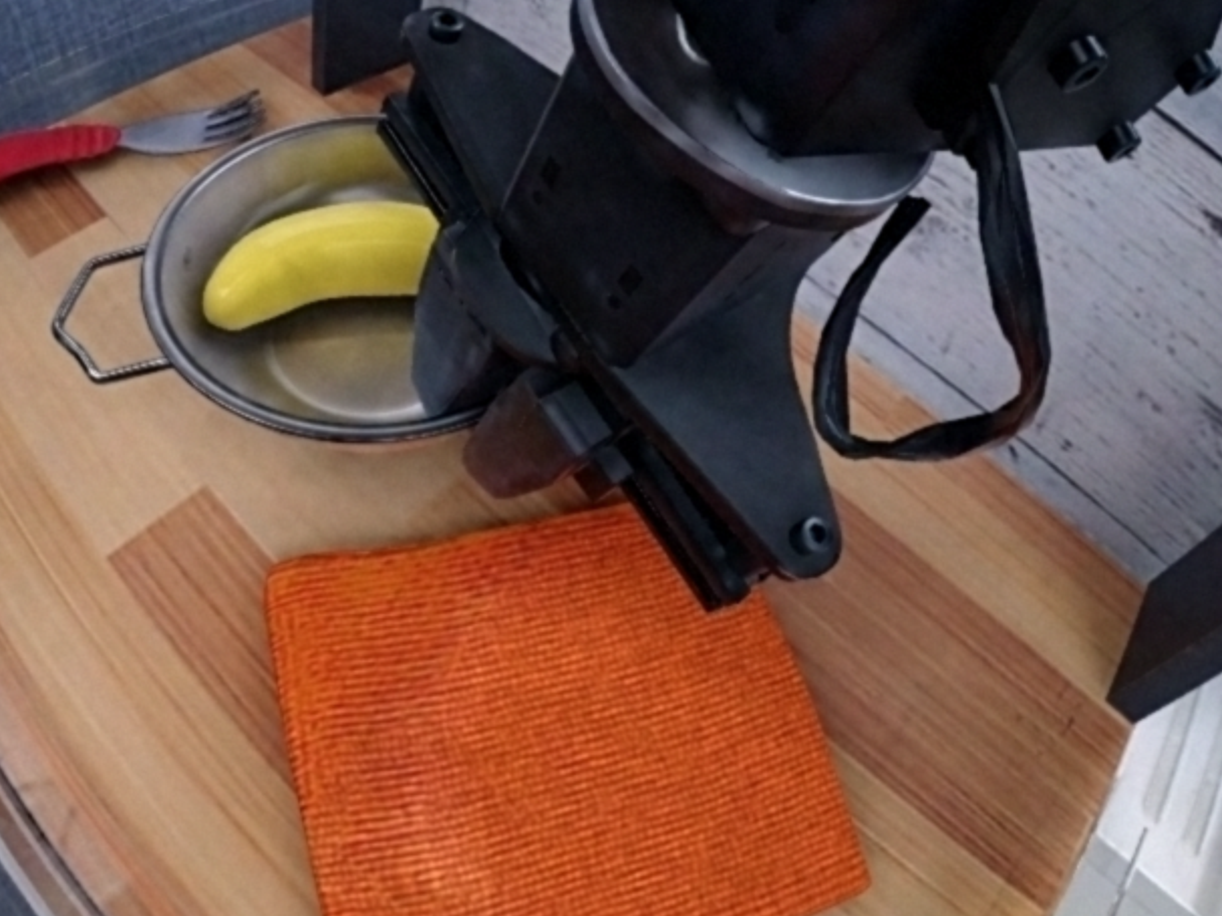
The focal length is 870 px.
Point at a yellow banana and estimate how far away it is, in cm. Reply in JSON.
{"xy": [373, 256], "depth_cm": 19.0}
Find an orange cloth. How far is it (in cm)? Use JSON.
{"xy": [554, 727], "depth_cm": 17.3}
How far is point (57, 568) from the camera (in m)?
0.18
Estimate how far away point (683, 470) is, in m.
0.11
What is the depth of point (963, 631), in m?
0.21
